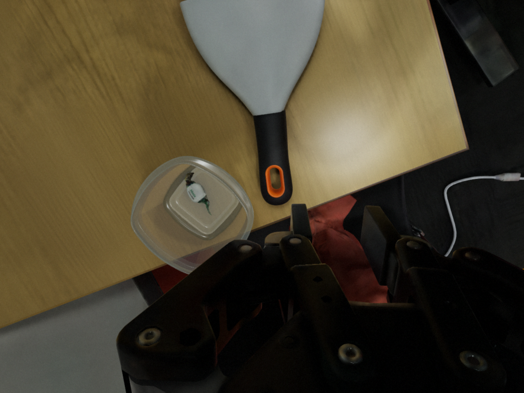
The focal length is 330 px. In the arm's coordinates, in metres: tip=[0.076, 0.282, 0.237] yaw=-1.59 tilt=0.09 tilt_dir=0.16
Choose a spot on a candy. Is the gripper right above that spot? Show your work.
Candy: pixel (197, 188)
Going straight down, the gripper lands at: (304, 150)
Error right in the image ≈ -0.125 m
Error up in the image ≈ -0.046 m
Image right, in the arm's axes = (cos(yaw), sin(yaw)) = (cos(-1.59), sin(-1.59)) = (-0.019, -1.000)
Image up, in the arm's axes = (-sin(yaw), cos(yaw)) = (1.000, -0.019)
Move = error right × image right + error up × image up = -0.125 × (-0.019, -1.000) + (-0.046) × (1.000, -0.019) = (-0.044, 0.126) m
New position = tip + move = (0.076, 0.282) + (-0.044, 0.126) = (0.032, 0.408) m
Distance to move = √((-0.044)² + 0.126²) = 0.133 m
Lined up (within 0.02 m)? 0.133 ≥ 0.02, so no
